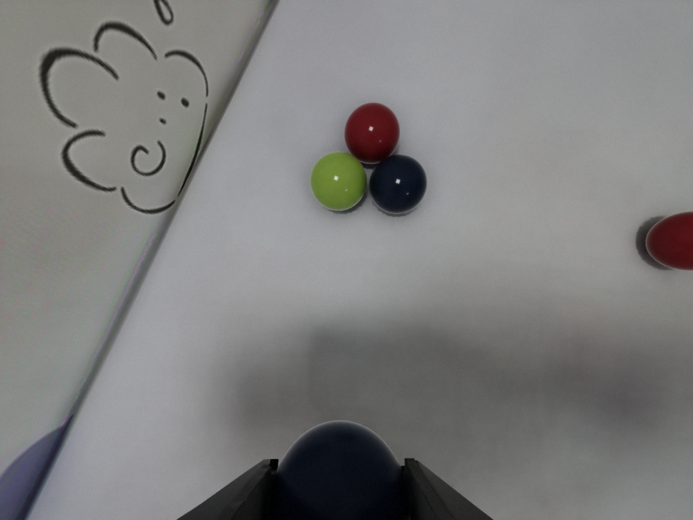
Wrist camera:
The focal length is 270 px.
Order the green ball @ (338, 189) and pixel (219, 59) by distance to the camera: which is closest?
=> green ball @ (338, 189)
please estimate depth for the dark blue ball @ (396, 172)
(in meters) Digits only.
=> 0.154
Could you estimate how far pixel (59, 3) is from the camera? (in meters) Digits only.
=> 0.108
